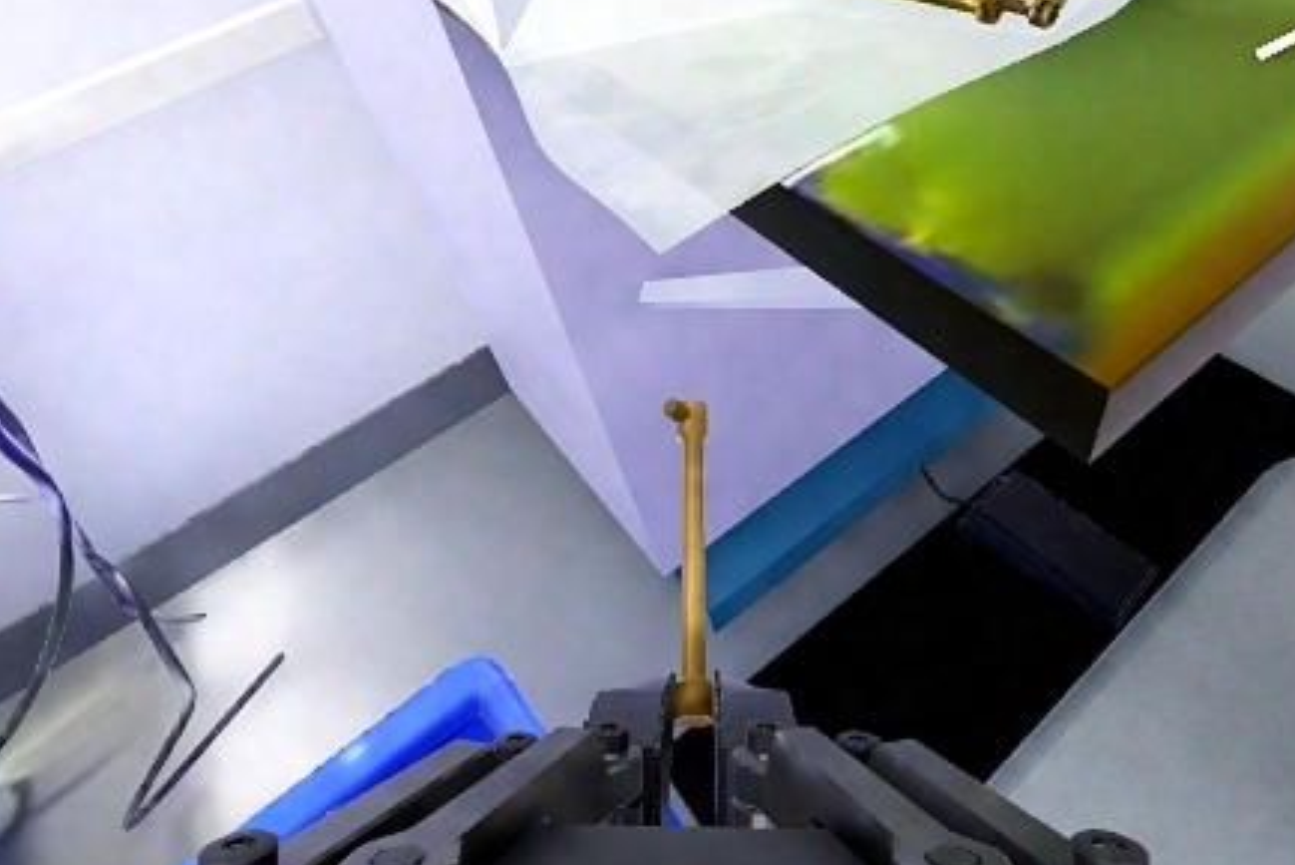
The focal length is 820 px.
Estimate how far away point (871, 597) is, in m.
1.053
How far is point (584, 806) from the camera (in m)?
0.106
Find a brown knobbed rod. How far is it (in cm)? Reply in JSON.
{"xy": [692, 704], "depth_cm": 17.4}
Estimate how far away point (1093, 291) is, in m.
0.227
